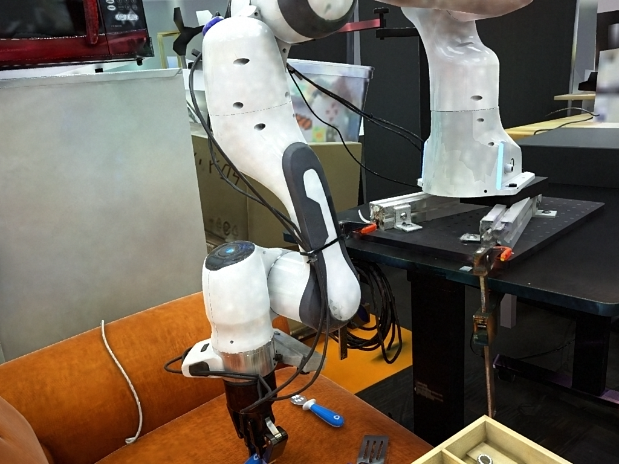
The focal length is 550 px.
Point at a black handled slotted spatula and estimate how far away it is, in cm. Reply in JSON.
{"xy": [362, 451], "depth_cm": 88.1}
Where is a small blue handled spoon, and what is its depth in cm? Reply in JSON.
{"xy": [307, 405], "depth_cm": 99.7}
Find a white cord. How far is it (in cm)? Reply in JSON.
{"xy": [129, 440], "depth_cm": 97.9}
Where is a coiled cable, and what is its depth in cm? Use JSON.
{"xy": [378, 269], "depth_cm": 94.2}
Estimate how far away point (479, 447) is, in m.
0.684
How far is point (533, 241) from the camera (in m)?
0.857
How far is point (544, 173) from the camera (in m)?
1.300
